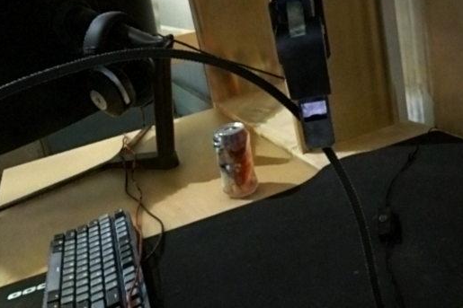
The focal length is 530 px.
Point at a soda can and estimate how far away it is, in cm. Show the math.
Position in the image: (234, 171)
Endpoints: (227, 124), (243, 196)
Apparent size = sqrt((243 - 227)^2 + (196 - 124)^2) = 74 px
Actual size: about 13.0 cm
Depth = focal length * actual size / apparent size = 530 * 13.0 / 74 = 93.1 cm
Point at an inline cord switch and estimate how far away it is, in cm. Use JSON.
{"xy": [385, 213], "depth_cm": 72.0}
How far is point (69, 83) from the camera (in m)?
1.156
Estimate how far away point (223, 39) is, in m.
1.537
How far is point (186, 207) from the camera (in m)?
0.940
